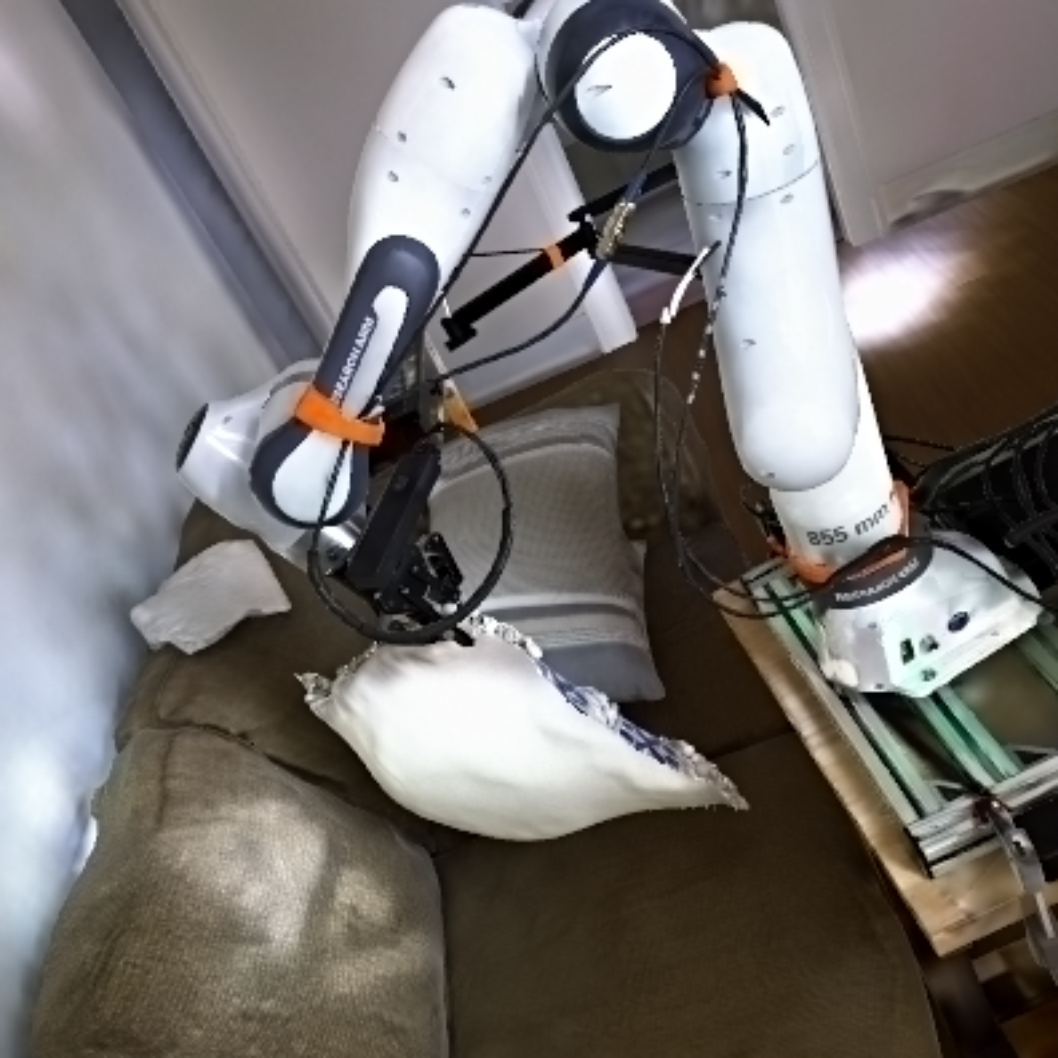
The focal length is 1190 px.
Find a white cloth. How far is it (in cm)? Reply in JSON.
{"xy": [180, 613], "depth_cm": 183.9}
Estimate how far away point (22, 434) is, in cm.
195.7
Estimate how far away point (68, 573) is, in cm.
193.2
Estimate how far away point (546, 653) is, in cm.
171.8
